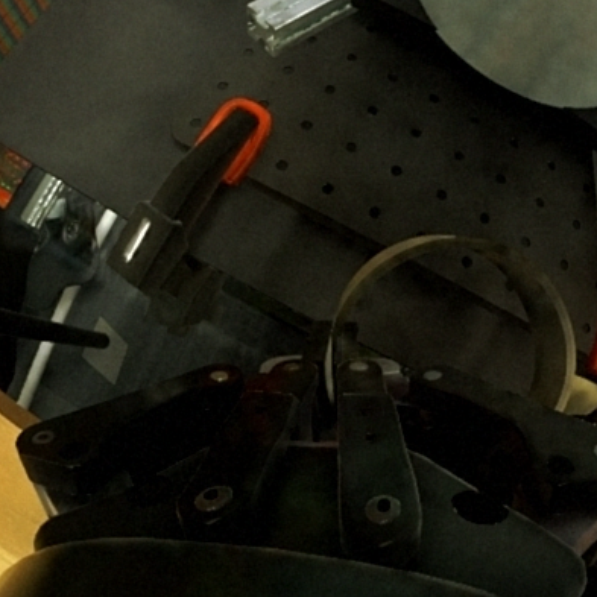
range delta pixel column 6, row 154 minus the beige tape roll at pixel column 553, row 356 (inches) = 28.3
camera distance pixel column 394, row 75 minus pixel column 126, row 272 (inches) = 2.1
depth to pixel column 529, row 368 (inches) = 8.7
depth to pixel column 593, row 190 (inches) = 8.8
d(pixel column 29, row 500, pixel column 529, row 368) (inches) = 10.3
